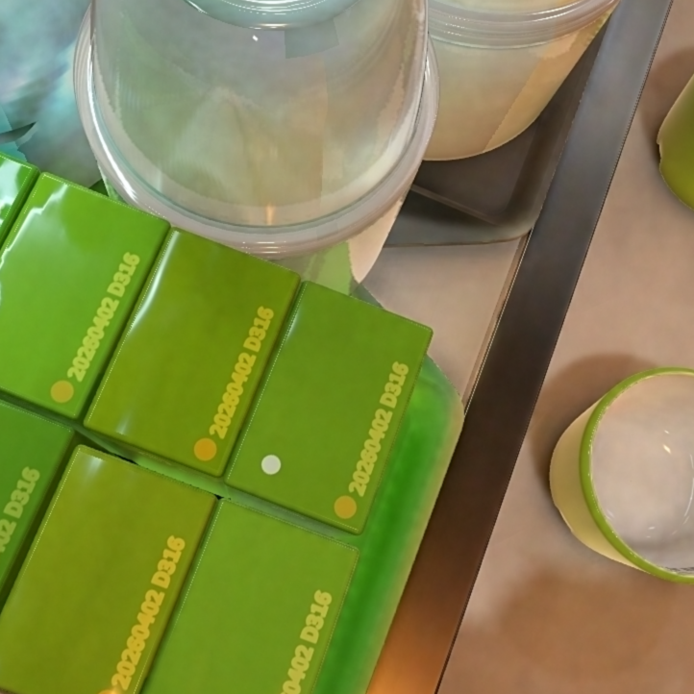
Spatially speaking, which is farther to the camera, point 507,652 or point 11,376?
point 507,652

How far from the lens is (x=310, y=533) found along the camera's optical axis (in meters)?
0.200

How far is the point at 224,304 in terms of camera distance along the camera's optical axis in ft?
0.698

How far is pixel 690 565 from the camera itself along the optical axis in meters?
0.393

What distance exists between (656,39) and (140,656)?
37.6 cm

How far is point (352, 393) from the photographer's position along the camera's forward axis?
8.31 inches

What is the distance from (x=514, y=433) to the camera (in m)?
0.327

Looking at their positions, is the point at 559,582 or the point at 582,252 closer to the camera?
the point at 582,252

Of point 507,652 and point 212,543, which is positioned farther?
point 507,652

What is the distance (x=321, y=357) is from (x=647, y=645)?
0.328 meters

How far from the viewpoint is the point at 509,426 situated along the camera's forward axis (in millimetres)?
327

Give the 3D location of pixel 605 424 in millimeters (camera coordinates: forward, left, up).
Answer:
(438, -151, -46)

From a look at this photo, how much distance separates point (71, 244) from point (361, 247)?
99mm

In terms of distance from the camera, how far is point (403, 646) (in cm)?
29.7

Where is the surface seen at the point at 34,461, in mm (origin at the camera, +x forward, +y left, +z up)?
(194, 85, -31)

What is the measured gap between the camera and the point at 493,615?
1.378ft

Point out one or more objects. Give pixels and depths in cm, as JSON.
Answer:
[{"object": "green drink carton", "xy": [119, 521], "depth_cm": 19.4}]

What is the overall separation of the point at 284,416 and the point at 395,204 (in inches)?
3.46
